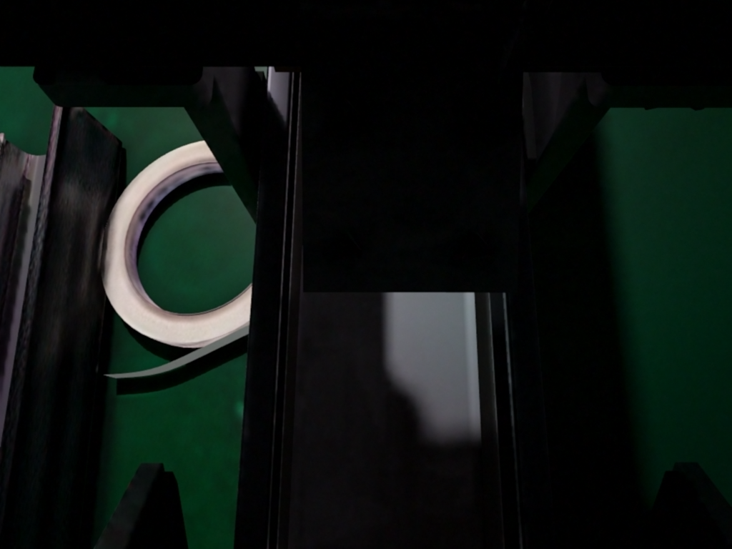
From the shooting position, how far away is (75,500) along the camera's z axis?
0.830 feet

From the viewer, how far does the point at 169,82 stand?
9.4cm

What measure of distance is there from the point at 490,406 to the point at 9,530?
0.608ft

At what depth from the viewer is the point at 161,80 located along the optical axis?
94 millimetres

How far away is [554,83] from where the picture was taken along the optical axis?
118mm

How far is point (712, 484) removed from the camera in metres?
0.102

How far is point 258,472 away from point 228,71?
0.075 meters

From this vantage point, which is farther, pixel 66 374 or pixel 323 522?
pixel 66 374

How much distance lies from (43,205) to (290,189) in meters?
0.163

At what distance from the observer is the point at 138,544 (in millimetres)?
92

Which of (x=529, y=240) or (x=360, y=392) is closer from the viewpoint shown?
(x=529, y=240)

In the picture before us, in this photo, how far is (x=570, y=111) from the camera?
111 millimetres

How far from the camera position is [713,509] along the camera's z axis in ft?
0.319

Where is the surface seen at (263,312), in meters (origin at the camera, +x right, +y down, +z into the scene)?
(-0.020, 0.007, 0.118)

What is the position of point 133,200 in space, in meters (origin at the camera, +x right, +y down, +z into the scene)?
(-0.116, -0.037, 0.295)

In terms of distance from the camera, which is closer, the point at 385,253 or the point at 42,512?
the point at 385,253

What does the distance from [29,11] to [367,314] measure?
0.108 metres
